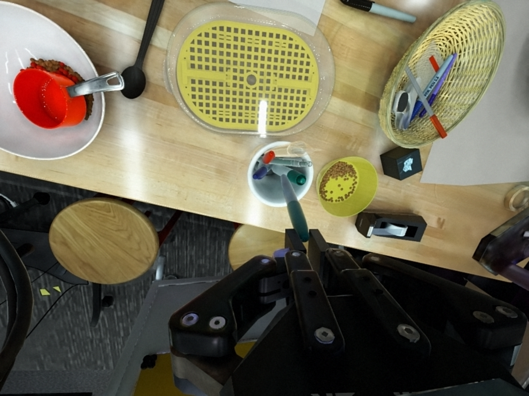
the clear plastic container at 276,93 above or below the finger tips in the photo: Above.
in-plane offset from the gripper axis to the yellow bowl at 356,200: Right by 17.3 centimeters and down by 4.3 centimeters.
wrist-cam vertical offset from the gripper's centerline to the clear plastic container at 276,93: Up by 14.3 centimeters.
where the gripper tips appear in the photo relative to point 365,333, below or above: Above.
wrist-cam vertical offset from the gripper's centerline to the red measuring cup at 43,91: Up by 14.5 centimeters.
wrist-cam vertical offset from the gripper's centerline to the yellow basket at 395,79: Up by 16.9 centimeters.
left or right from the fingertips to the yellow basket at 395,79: Right.
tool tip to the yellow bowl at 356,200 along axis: 29.3 centimeters.
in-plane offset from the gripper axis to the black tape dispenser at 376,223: Right by 21.6 centimeters and down by 9.0 centimeters.
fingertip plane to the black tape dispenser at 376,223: 28.4 centimeters.
